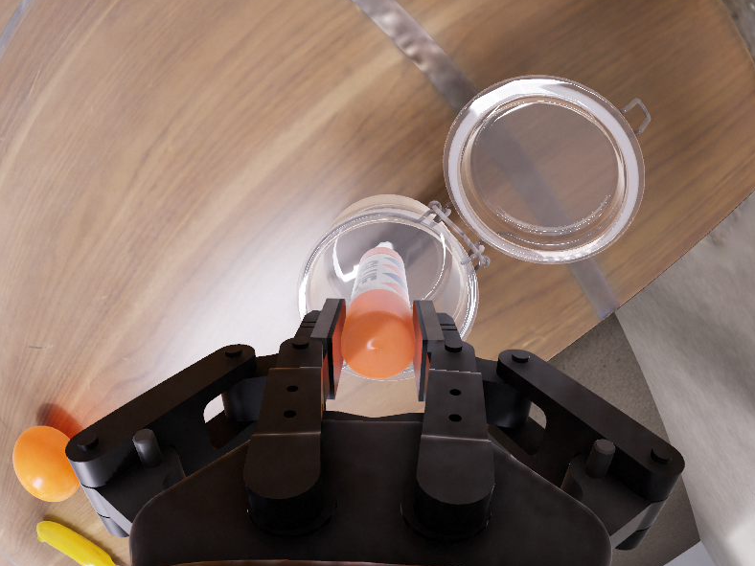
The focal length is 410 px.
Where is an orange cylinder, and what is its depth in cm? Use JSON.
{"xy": [381, 341], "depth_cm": 14.3}
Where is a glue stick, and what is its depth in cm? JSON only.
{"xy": [380, 271], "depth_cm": 18.5}
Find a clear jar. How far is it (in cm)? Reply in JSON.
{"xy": [557, 176], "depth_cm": 15.0}
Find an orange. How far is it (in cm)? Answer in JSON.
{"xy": [33, 470], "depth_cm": 25.8}
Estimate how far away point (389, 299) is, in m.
0.152
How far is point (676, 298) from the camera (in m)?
0.633
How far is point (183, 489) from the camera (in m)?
0.063
